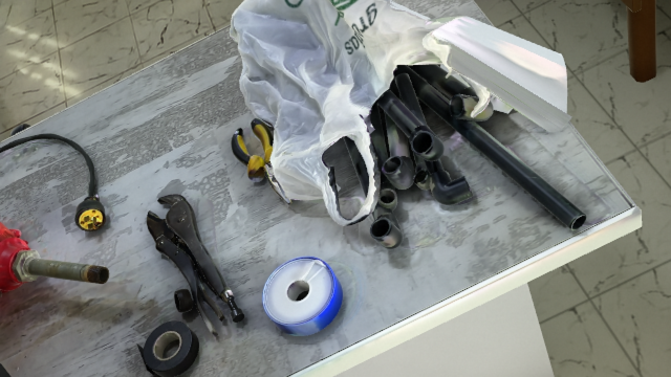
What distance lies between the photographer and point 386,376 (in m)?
1.450

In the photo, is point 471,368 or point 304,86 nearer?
point 304,86

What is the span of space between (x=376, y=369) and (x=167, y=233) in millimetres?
583

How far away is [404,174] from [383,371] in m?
0.645

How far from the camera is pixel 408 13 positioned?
902 mm

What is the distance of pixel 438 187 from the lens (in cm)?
87.7

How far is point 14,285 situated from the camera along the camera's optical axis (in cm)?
96.9

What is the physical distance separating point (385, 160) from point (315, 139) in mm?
88

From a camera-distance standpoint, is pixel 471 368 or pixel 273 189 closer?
pixel 273 189

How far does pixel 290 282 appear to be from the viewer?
868 mm

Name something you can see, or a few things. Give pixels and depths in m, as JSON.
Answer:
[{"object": "white plastic bag", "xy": [349, 49], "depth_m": 0.980}, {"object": "black pipe", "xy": [448, 197], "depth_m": 0.871}, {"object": "dark locking pliers", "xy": [166, 229], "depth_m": 0.991}, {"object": "water pump", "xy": [25, 259], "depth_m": 0.952}]

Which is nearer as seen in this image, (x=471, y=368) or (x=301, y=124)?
(x=301, y=124)

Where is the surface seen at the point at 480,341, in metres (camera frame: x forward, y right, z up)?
(1.473, 0.271, -0.286)

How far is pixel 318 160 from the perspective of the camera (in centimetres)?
91.2

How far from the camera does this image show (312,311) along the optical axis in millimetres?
837

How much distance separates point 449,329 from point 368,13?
67.3 centimetres

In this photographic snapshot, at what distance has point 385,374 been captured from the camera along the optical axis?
144.3 cm

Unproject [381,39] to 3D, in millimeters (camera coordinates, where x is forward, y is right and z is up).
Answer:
(914, 53, 173)
